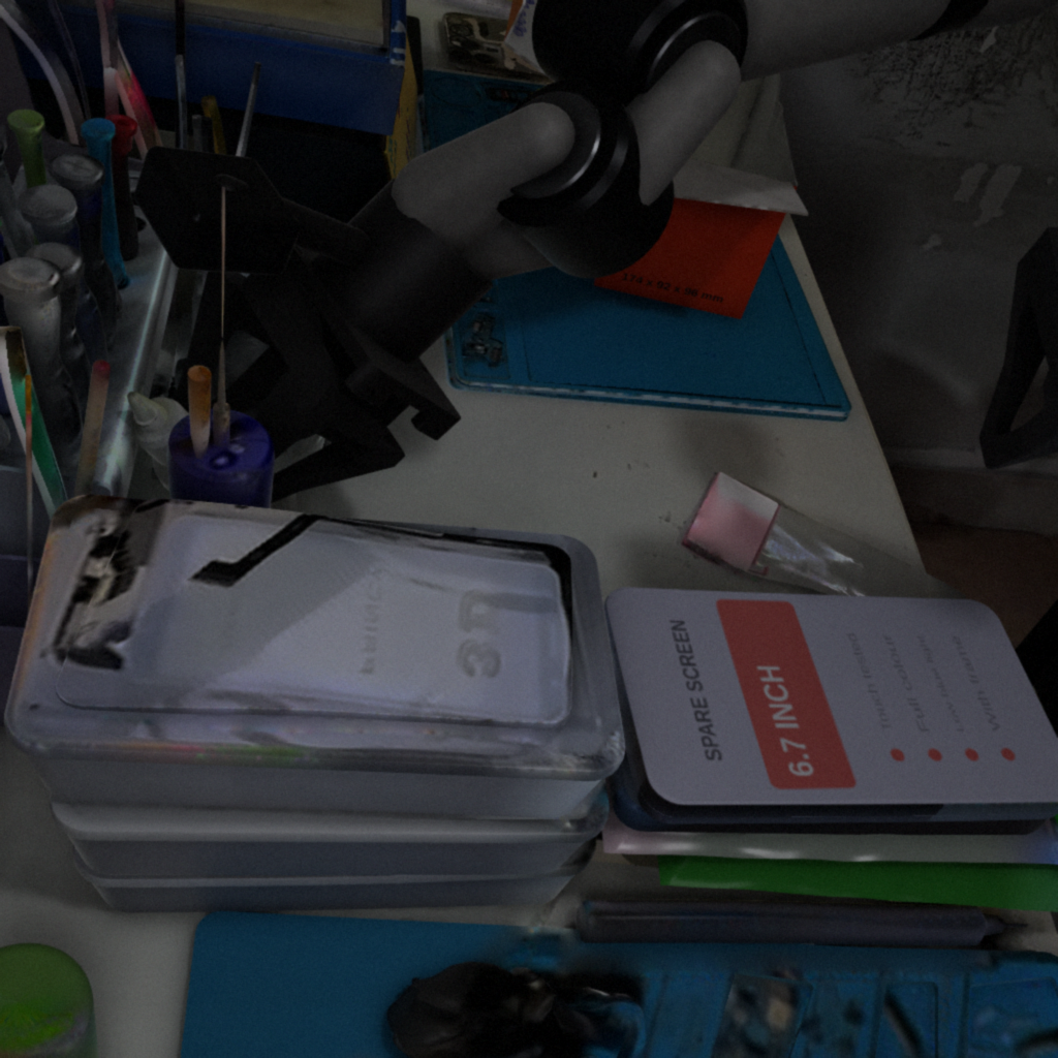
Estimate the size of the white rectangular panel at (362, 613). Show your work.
True size: about 15.5 cm
Endpoints: (89, 602), (572, 622)
Apparent size = sqrt((572 - 89)^2 + (622 - 602)^2) = 483 px
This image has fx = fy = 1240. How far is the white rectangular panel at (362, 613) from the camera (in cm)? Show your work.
Depth = focal length * true size / apparent size = 1240 * 15.5 / 483 = 39.8 cm
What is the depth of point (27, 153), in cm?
47.4
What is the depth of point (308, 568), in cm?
41.1
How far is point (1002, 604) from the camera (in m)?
1.799
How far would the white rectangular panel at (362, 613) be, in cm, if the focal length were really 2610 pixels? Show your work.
Depth = focal length * true size / apparent size = 2610 * 15.5 / 483 = 83.8 cm
